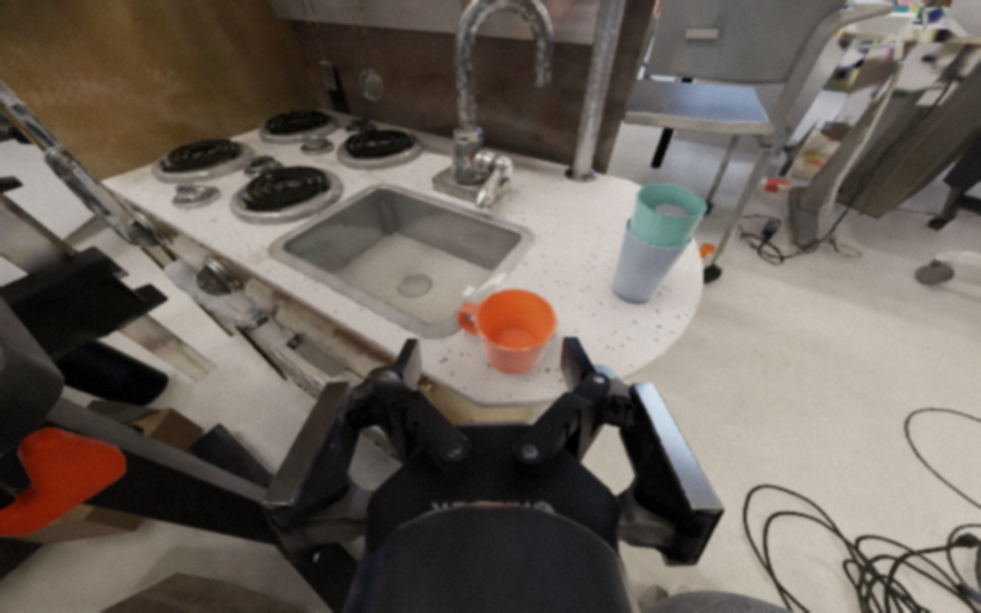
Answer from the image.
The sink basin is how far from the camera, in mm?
Roughly 449 millimetres.

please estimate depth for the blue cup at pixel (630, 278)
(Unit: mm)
The depth is 267 millimetres.

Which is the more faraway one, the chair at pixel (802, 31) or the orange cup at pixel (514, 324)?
Farther: the chair

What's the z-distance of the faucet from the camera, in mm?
Approximately 293 millimetres.

